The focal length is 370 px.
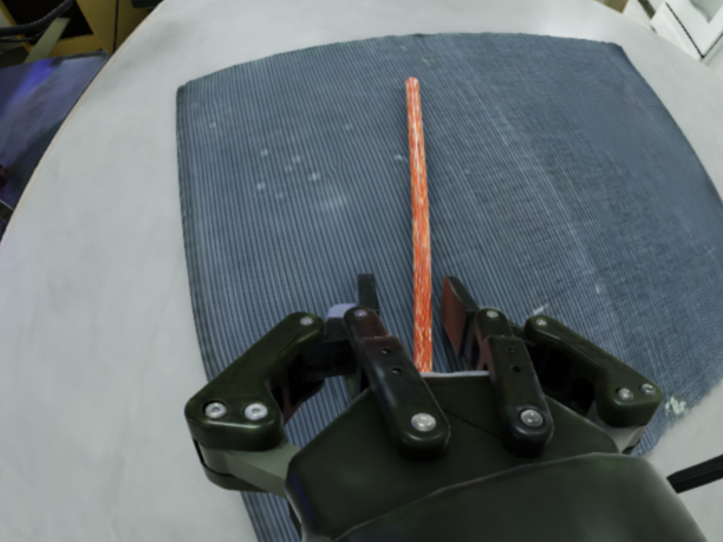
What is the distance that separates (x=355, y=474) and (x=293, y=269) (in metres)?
0.13

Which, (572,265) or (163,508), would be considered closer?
(163,508)

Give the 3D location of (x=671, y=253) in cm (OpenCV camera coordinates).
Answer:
(22.3, -1.3, 19.9)

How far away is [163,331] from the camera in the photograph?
17.1 centimetres

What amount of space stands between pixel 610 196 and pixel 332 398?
22.0 cm

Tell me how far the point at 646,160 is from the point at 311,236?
0.885ft

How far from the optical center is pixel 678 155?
9.23 inches

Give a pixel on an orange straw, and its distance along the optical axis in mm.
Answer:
(421,175), 194 mm

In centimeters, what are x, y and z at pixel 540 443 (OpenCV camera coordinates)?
(3.8, 3.7, 6.7)

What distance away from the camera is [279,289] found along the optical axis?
0.586ft

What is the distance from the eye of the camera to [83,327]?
0.17m

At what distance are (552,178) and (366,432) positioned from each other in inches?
8.04

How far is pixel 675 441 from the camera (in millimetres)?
159

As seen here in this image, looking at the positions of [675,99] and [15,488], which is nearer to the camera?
[15,488]

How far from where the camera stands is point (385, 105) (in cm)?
22.2

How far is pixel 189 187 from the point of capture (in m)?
0.20

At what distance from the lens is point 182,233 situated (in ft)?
0.62

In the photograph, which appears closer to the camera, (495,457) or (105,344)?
(495,457)
